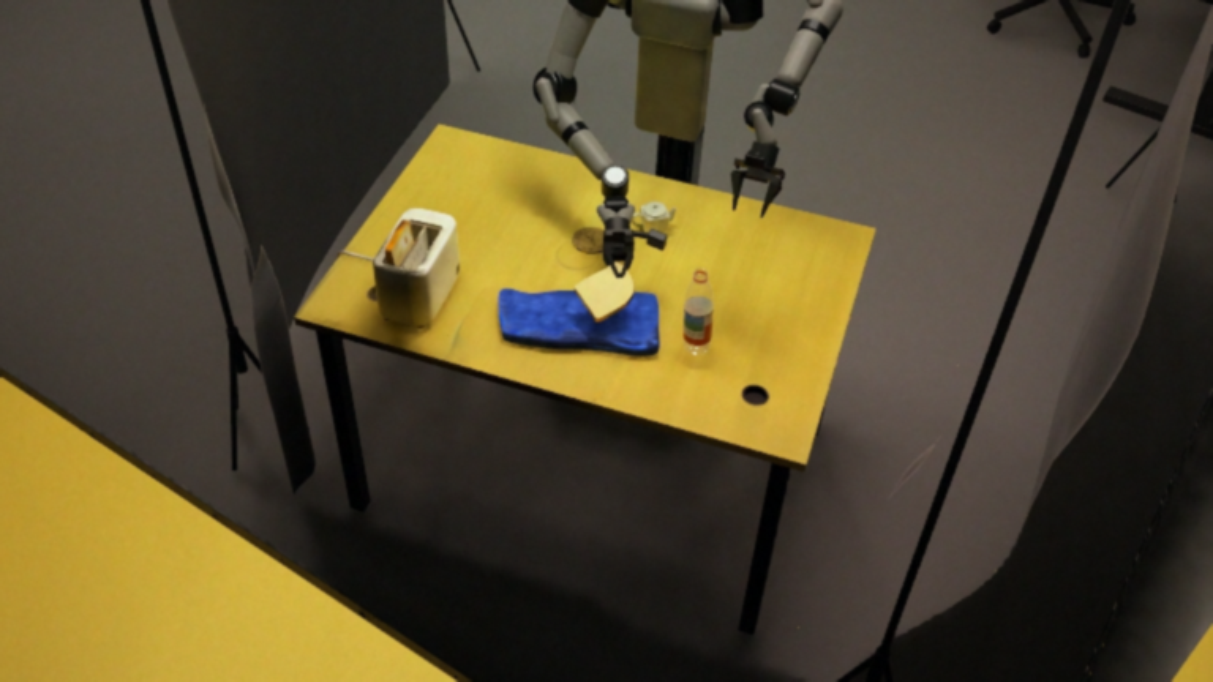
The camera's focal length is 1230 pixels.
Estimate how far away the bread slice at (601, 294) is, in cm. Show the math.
Physical size ≈ 12.2 cm
Opposite edges: (584, 305), (631, 277)
Size in pixels = √((631 - 584)² + (305 - 277)²) = 55 px
Depth = focal length · physical size / size in pixels = 1230 · 12.2 / 55 = 272.8 cm
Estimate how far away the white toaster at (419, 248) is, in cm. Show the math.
Physical size ≈ 26.4 cm
Opposite edges: (403, 323), (429, 209)
Size in pixels = √((429 - 403)² + (323 - 209)²) = 117 px
Depth = focal length · physical size / size in pixels = 1230 · 26.4 / 117 = 277.5 cm
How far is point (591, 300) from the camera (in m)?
2.669
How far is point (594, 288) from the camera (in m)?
2.681
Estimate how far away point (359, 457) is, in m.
3.137
